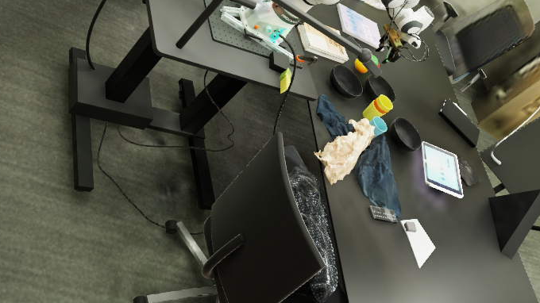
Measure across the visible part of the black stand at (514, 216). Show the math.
Physical size: about 24.7 cm
Edge pixels: (489, 200), (531, 227)
Size in the image = sqrt((531 - 489)^2 + (227 - 200)^2) = 50 px
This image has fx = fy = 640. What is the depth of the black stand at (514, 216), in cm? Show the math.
Depth = focal length * physical size / size in the image = 640 * 24.7 / 50 = 316.2 cm
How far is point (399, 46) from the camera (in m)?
2.973
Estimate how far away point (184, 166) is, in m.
3.066
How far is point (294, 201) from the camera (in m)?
1.890
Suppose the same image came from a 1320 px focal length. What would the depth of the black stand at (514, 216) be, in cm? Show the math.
Depth = focal length * physical size / size in the image = 1320 * 24.7 / 50 = 652.1 cm
